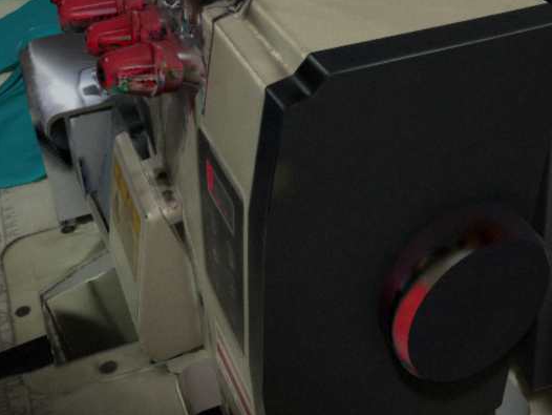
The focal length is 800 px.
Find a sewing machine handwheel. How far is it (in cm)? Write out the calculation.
Pixel: (480, 302)
Endpoints: (397, 357), (529, 225)
Apparent span = sqrt((529 - 397)**2 + (357 - 225)**2) = 187 px
Physical span ~ 6.9 cm
Depth = focal length * physical span / apparent span = 800 * 6.9 / 187 = 29.5 cm
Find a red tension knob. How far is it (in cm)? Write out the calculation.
Pixel: (127, 74)
Endpoints: (96, 69), (183, 69)
Apparent span = 183 - 96 = 87 px
Physical span ~ 3.3 cm
Depth = focal length * physical span / apparent span = 800 * 3.3 / 87 = 30.3 cm
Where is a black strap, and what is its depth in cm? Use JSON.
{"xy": [3, 368], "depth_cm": 41.8}
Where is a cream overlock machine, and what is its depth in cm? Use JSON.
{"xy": [406, 65], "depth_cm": 24.9}
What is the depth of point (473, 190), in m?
0.29
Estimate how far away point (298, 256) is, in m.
0.27
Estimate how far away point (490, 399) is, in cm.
37.5
